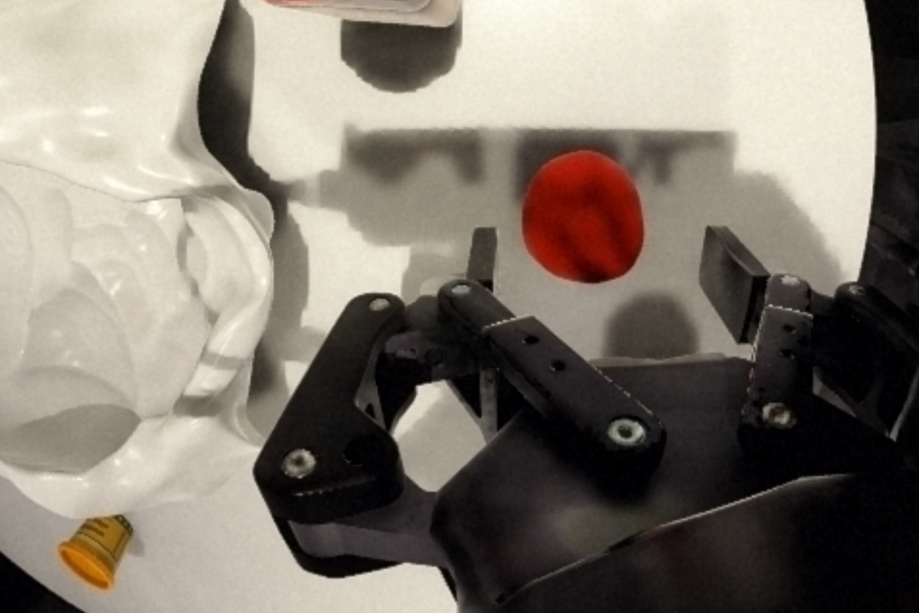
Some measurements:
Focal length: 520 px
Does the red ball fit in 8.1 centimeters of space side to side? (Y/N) Y
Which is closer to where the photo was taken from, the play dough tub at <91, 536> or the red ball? the red ball
